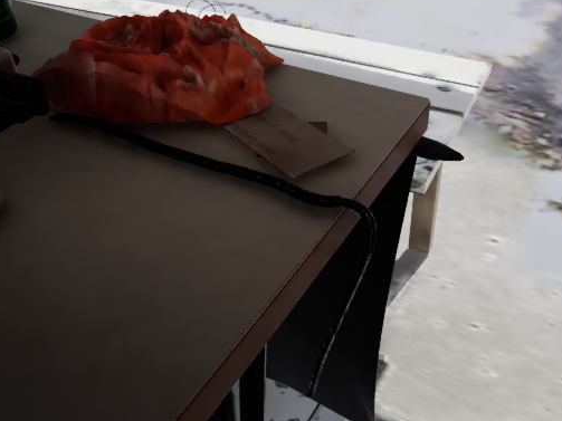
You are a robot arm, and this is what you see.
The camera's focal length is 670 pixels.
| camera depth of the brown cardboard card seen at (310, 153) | 33.1 cm. |
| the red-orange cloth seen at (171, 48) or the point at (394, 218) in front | The red-orange cloth seen at (171, 48). |
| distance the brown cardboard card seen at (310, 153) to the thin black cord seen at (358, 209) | 4.9 cm. |
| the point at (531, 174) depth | 176.1 cm. |
